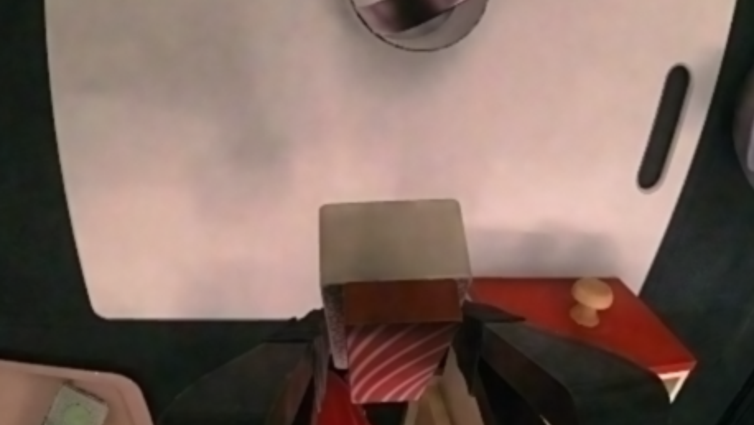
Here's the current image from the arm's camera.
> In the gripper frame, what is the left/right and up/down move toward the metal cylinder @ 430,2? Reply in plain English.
The offset is 1.4 centimetres right and 9.0 centimetres up.
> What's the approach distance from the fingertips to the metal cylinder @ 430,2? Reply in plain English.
Looks like 2.9 centimetres.
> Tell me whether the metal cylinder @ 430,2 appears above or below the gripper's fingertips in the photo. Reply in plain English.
In the photo, the metal cylinder @ 430,2 is above the gripper's fingertips.
